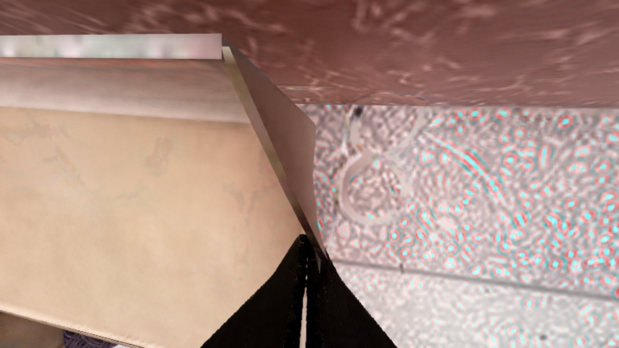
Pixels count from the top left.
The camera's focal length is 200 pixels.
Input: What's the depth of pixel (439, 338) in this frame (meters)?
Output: 0.252 m
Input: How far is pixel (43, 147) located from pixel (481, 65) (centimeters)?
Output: 33.2 cm
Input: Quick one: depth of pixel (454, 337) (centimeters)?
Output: 24.9 cm
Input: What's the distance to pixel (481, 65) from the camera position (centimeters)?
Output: 13.5 cm
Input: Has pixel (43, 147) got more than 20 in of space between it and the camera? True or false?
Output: false
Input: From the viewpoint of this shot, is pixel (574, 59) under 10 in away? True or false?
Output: true
